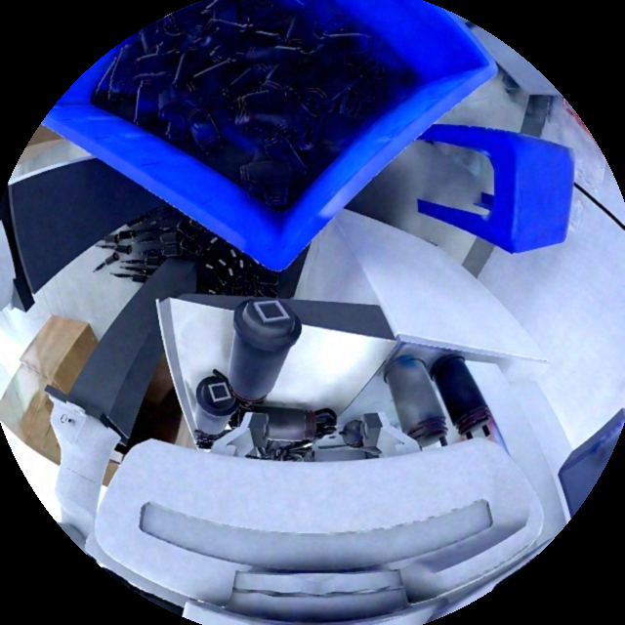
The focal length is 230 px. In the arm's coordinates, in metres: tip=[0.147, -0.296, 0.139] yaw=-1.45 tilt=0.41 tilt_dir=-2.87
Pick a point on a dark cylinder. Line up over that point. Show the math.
Dark cylinder: at (278, 330)
Going straight down, the gripper lands at: (309, 348)
Offset right in the image ≈ -0.018 m
Offset up in the image ≈ 0.056 m
Image right, in the arm's axes = (cos(yaw), sin(yaw)) = (cos(-1.45), sin(-1.45)) = (0.121, -0.993)
Image up, in the arm's axes = (-sin(yaw), cos(yaw)) = (0.993, 0.121)
Move = offset right × image right + offset up × image up = -0.018 × (0.121, -0.993) + 0.056 × (0.993, 0.121) = (0.053, 0.025) m
New position = tip + move = (0.147, -0.296) + (0.053, 0.025) = (0.200, -0.271) m
Length of the move = √(0.053² + 0.025²) = 0.059 m
Lined up before the move (within 0.02 m)? 0.059 ≥ 0.02, so no
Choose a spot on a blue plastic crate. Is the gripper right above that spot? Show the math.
Blue plastic crate: at (325, 198)
Going straight down, the gripper lands at: (309, 348)
Offset right in the image ≈ 0.030 m
Offset up in the image ≈ 0.097 m
Image right, in the arm's axes = (cos(yaw), sin(yaw)) = (cos(-1.45), sin(-1.45)) = (0.121, -0.993)
Image up, in the arm's axes = (-sin(yaw), cos(yaw)) = (0.993, 0.121)
Move = offset right × image right + offset up × image up = 0.030 × (0.121, -0.993) + 0.097 × (0.993, 0.121) = (0.100, -0.018) m
New position = tip + move = (0.147, -0.296) + (0.100, -0.018) = (0.247, -0.314) m
Length of the move = √(0.100² + (-0.018)²) = 0.102 m
Lined up (within 0.02 m)? 0.102 ≥ 0.02, so no
